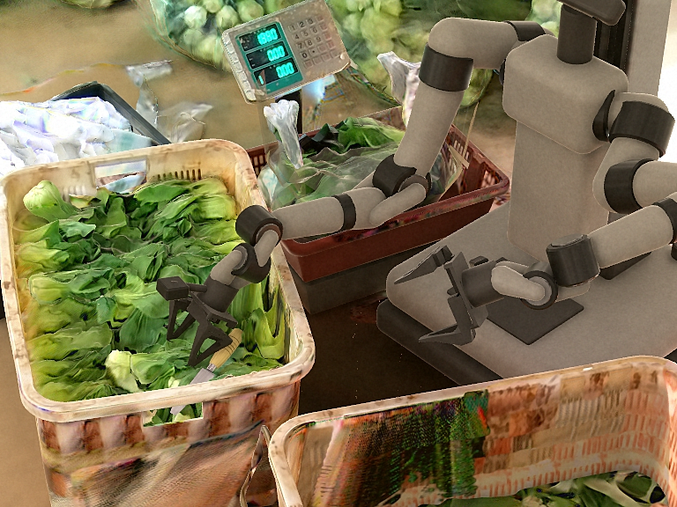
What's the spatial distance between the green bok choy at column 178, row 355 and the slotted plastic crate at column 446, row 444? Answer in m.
0.50 metres
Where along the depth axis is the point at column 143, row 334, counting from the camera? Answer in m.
2.88 metres
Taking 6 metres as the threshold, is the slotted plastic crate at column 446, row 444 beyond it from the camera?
no
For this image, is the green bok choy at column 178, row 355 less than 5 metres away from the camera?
yes
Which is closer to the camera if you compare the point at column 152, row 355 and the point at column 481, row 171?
the point at column 152, row 355
